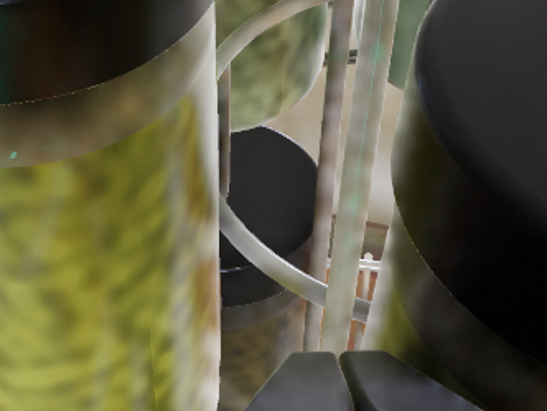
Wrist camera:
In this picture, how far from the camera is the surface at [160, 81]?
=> 4.8 in
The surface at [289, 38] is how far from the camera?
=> 8.4 in
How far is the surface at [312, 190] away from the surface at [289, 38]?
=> 2.3 in
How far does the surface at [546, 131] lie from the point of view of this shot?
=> 3.6 in
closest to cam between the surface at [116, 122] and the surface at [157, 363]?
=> the surface at [116, 122]
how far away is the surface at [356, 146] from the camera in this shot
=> 5.4 in
